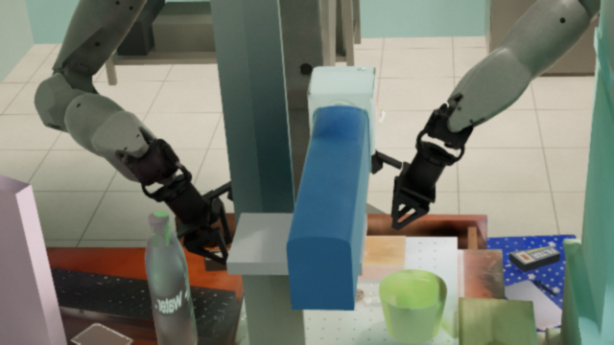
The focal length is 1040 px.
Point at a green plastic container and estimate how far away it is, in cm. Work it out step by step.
Location: (414, 322)
Edges: (381, 306), (444, 306)
Size in the image = 444 − 381 = 63 px
True size ≈ 9.5 cm
Distance = focal length × true size / size in the image = 1040 × 9.5 / 63 = 156.8 cm
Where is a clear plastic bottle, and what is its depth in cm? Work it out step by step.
Location: (168, 308)
Edges: (149, 292), (189, 286)
Size in the image = √((189 − 149)² + (292 − 286)²) = 40 px
True size ≈ 6.2 cm
Distance = focal length × true size / size in the image = 1040 × 6.2 / 40 = 161.2 cm
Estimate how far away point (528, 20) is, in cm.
183.7
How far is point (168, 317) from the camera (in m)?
1.604
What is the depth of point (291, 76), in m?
1.976
